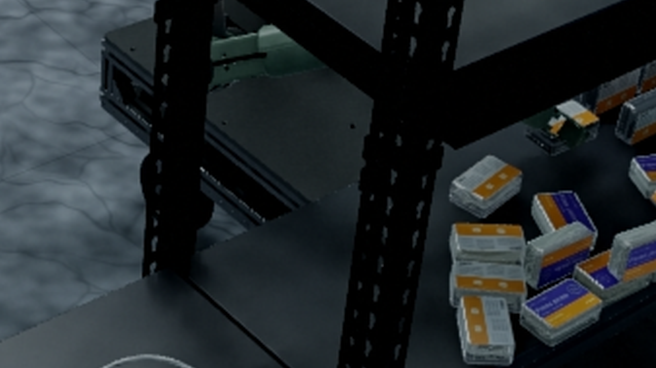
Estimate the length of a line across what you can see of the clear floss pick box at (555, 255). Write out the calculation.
Physical span ~ 9.0 cm
Edges: (525, 268), (591, 240)
Span in pixels = sqrt((591 - 525)**2 + (268 - 240)**2) = 72 px
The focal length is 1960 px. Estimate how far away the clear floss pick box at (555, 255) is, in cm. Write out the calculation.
Depth = focal length * physical span / span in pixels = 1960 * 9.0 / 72 = 245.0 cm
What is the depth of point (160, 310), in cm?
221.8
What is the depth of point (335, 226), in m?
2.384
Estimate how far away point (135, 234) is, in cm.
321.5
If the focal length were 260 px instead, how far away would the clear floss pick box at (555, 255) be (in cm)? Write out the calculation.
Depth = focal length * physical span / span in pixels = 260 * 9.0 / 72 = 32.5 cm
